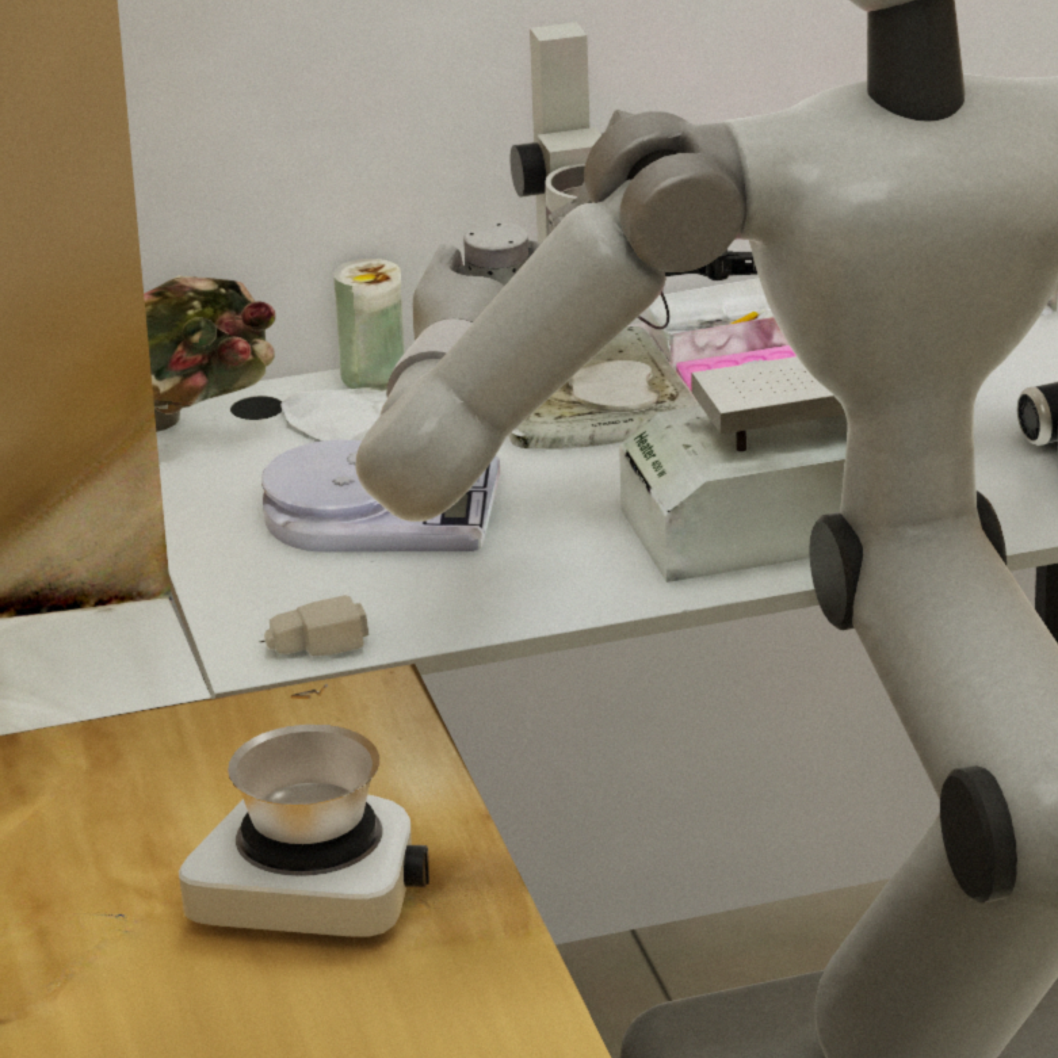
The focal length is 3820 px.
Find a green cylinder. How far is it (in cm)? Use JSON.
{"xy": [359, 337], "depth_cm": 381.5}
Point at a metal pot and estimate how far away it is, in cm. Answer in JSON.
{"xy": [289, 791], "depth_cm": 305.0}
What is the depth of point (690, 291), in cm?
397.2
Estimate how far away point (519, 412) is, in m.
3.17
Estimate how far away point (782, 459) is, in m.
3.51
